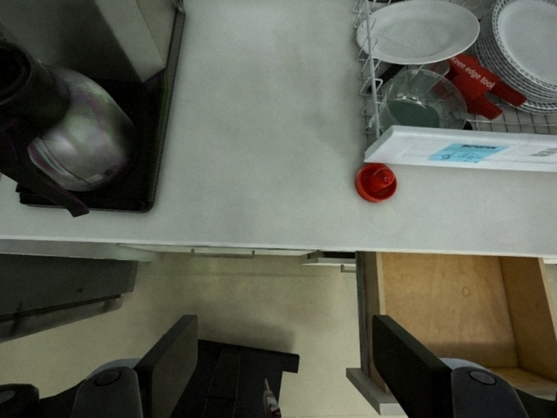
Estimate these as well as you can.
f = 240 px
Prompt: Give me the direct distance from the coffee carafe located at x=21, y=108 to point x=139, y=56. Answer in a sentence.
Response: Measured in 3D, the distance from the coffee carafe located at x=21, y=108 to point x=139, y=56 is 0.192 meters.

Prompt: Please compute the straight-line distance between the white wire dish rack located at x=556, y=155 and point x=292, y=32. Answer in a sentence.
Response: The estimated distance from point x=292, y=32 to the white wire dish rack located at x=556, y=155 is 0.546 meters.

Prompt: Tell which is farther away: point x=123, y=347 or the coffee carafe located at x=21, y=108. Answer in a sentence.
Response: Of point x=123, y=347 and the coffee carafe located at x=21, y=108, the more distant from the viewpoint is point x=123, y=347.

Prompt: Depth reading at point x=344, y=132? Tell me briefly.
Response: Point x=344, y=132 has a depth from the camera of 0.497 meters.

Prompt: which of point x=136, y=301 and the white wire dish rack located at x=556, y=155 does the camera see from farther away
Answer in a sentence.
Response: Comparing how far point x=136, y=301 and the white wire dish rack located at x=556, y=155 are from the camera, the farther is point x=136, y=301.

Prompt: Estimate the distance between the camera and point x=139, y=56. Answer in a sentence.
Response: From the look of it, point x=139, y=56 is 0.382 meters from the camera.

